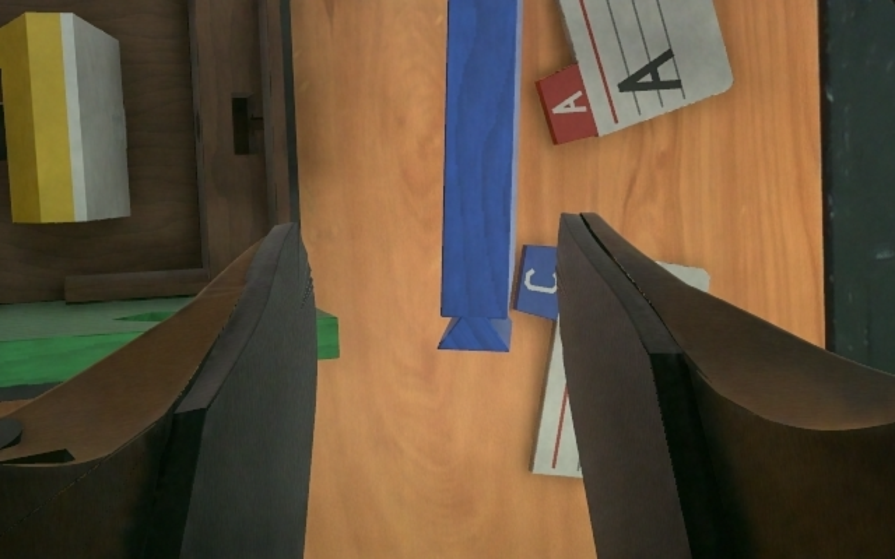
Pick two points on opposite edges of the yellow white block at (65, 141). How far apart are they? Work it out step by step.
Actual size ≈ 5.2 cm
Opposite edges: (56, 12), (72, 221)
Size in pixels = sqrt((72 - 56)^2 + (221 - 12)^2) = 210 px
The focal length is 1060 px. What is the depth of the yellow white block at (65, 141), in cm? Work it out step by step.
Depth = focal length * actual size / size in pixels = 1060 * 5.2 / 210 = 26.2 cm
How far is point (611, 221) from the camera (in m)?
0.40
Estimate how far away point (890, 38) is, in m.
0.44
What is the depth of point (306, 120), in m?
0.36
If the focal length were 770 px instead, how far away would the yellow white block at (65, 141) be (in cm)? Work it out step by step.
Depth = focal length * actual size / size in pixels = 770 * 5.2 / 210 = 19.1 cm
